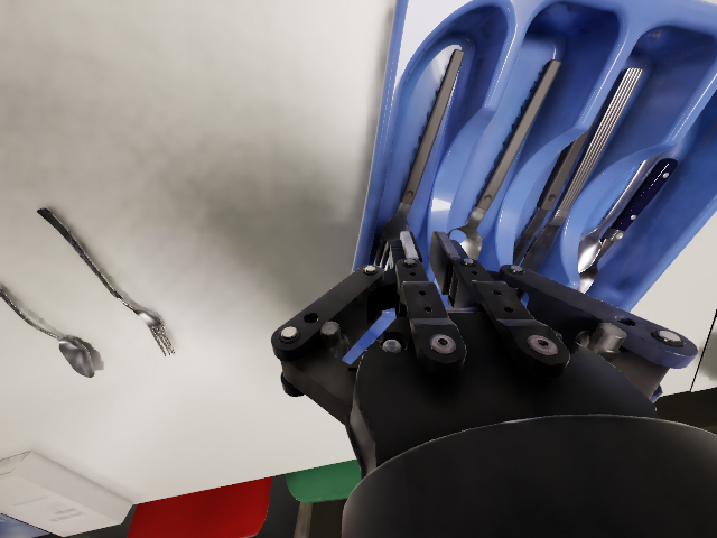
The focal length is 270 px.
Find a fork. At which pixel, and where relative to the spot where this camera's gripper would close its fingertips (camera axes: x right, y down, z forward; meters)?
[410, 189], offset (0.007, -0.056, 0.072)

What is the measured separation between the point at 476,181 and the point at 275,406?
419 mm

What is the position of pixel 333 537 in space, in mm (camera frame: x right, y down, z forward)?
(-112, 1192, 1196)

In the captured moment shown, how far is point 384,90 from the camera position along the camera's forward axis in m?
0.177

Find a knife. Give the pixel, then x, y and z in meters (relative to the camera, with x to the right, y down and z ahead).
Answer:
[567,195], at (0.192, -0.067, 0.247)

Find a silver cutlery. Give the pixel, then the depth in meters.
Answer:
[151,317], 0.329 meters

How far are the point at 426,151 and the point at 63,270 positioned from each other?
1.327 ft

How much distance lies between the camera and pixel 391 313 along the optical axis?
0.268m

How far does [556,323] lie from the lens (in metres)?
0.102

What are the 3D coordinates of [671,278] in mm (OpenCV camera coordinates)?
(353, 11, 303)

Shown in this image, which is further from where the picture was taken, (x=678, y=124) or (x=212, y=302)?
(x=212, y=302)

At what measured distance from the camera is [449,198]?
0.815ft

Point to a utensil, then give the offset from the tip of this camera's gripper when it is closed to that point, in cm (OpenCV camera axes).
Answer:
[487, 192], offset (7.7, -5.4, 7.3)

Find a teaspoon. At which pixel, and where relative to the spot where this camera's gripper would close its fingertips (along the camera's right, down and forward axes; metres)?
(659, 182), offset (0.227, -0.063, 0.071)

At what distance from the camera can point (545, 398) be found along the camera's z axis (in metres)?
0.065

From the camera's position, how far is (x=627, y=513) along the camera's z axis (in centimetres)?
2.7

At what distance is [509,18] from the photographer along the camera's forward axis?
158 millimetres

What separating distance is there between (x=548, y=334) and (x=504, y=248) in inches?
8.08

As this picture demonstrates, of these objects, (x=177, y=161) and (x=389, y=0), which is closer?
(x=389, y=0)

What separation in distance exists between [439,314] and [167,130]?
27.2 centimetres

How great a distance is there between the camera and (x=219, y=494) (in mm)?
743

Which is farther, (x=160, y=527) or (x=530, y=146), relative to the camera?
(x=160, y=527)
